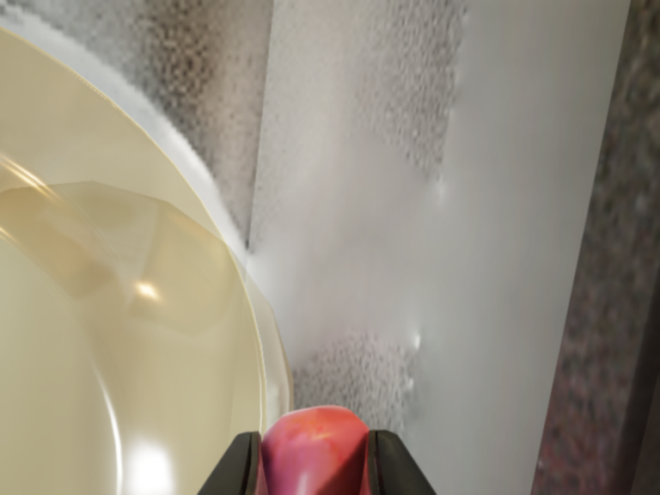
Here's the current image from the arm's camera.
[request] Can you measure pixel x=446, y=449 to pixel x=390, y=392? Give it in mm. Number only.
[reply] 25
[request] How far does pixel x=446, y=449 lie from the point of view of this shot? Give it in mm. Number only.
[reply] 145
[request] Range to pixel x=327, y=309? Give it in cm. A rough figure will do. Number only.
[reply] 19
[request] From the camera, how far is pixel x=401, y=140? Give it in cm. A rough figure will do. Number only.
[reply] 17
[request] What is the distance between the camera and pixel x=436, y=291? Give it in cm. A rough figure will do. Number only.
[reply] 15
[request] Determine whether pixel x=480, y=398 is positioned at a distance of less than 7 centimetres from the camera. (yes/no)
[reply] no
